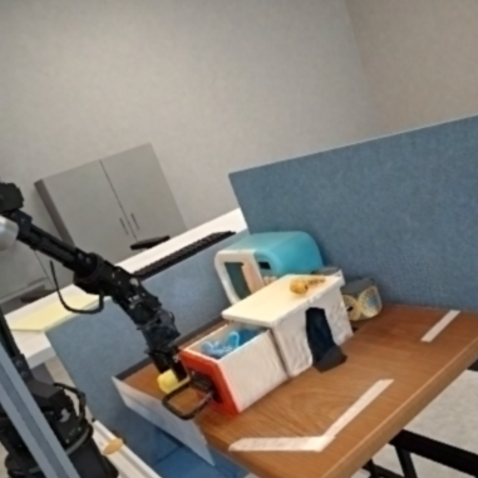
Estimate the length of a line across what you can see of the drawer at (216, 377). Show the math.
Real size ≈ 18.4 cm
Endpoints: (165, 407), (277, 343)
Apparent size = sqrt((277 - 165)^2 + (407 - 343)^2) = 129 px
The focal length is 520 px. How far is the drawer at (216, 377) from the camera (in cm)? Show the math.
Depth = focal length * real size / apparent size = 520 * 18.4 / 129 = 74.2 cm
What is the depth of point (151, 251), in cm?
200.4
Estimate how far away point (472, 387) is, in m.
1.738
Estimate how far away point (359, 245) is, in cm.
89.8
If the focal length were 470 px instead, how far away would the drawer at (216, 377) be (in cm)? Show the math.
Depth = focal length * real size / apparent size = 470 * 18.4 / 129 = 67.0 cm
